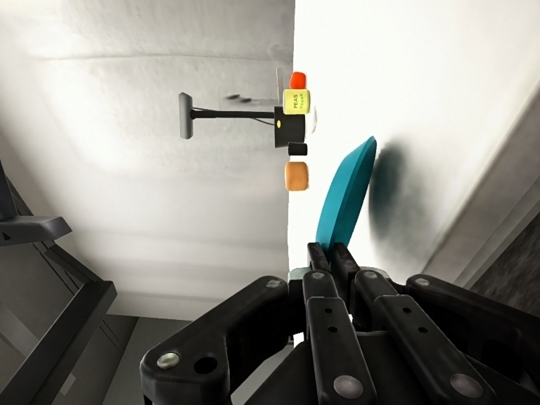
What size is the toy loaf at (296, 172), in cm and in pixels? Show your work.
Real span ~ 6.3 cm
Endpoints: (296, 161), (296, 191)
Span in pixels = 191 - 161 = 30 px
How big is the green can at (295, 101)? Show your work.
Real span ~ 5.1 cm
Endpoints: (283, 101), (310, 101)
Span in pixels = 310 - 283 = 27 px
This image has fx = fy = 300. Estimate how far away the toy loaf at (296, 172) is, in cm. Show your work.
Distance from the camera = focal length * real span / span in pixels = 300 * 6.3 / 30 = 63.0 cm
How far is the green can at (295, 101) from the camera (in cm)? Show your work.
Distance from the camera = focal length * real span / span in pixels = 300 * 5.1 / 27 = 56.7 cm
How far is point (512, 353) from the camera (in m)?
0.099
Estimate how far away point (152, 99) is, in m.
1.780
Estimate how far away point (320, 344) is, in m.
0.076
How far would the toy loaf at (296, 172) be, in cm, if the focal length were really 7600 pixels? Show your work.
Distance from the camera = focal length * real span / span in pixels = 7600 * 6.3 / 30 = 1596.0 cm
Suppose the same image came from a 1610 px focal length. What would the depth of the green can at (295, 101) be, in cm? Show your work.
Distance from the camera = focal length * real span / span in pixels = 1610 * 5.1 / 27 = 304.1 cm
